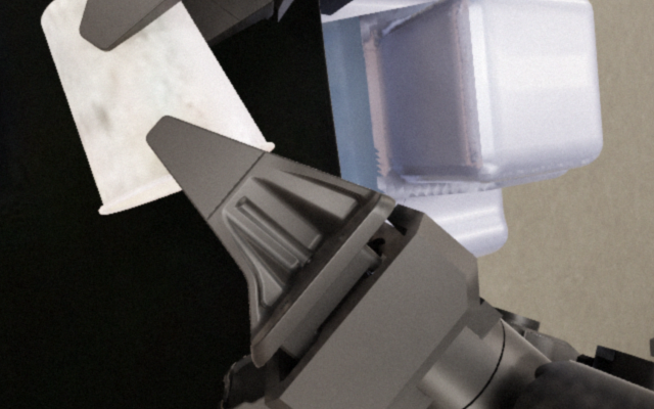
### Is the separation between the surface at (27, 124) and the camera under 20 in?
Yes.

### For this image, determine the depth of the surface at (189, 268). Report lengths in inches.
14.4

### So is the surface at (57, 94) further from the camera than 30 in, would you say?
No.

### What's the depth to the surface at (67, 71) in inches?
6.6

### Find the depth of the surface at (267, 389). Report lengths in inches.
4.8

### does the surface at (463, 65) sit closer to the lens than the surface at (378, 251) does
No.

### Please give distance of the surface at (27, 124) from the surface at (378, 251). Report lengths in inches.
10.2

